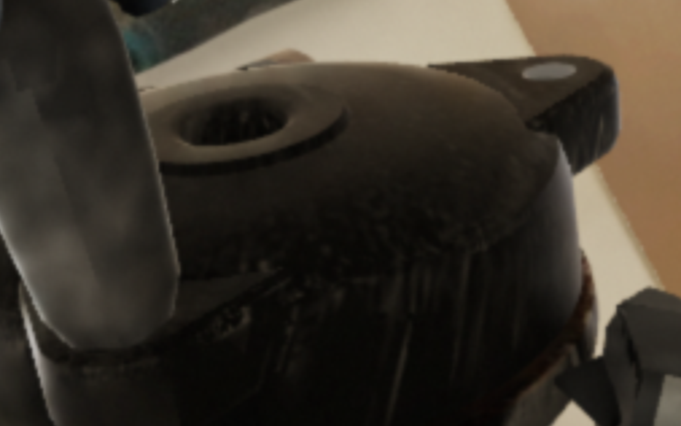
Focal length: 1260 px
distance from camera to the dark pointed capsule at column 44, row 63, in centimetres? No need to be exact. -> 11 cm or so.
Could you tell me how far apart the dark pointed capsule at column 44, row 63 and the point at column 316, row 397 really are, in centimetres? No need to be exact. -> Approximately 5 cm.
How far apart, point to point, are the point at column 114, row 146 and the point at column 149, row 208, in centimetres? No need to be exact. -> About 1 cm, straight-line.
How far off is the point at column 141, row 368 from whoever took this picture, in centimetres? No need to be exact. -> 13 cm.
Quick check: how far is the point at column 55, row 22 from the point at column 141, row 368, in centimetres? No need to be exact. -> They're about 4 cm apart.
i need the depth for the point at column 55, row 22
In centimetres, please. No need to be exact. -> I'd estimate 11 cm.
